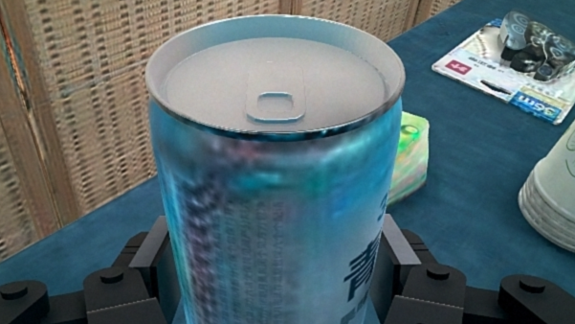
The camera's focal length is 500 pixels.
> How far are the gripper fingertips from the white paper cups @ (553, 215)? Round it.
~23 centimeters.
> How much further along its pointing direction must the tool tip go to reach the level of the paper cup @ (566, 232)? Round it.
~14 centimeters.
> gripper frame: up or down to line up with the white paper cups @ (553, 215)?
Down.
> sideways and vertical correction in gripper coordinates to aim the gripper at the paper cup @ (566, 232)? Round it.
Right: 18 centimeters; down: 6 centimeters.
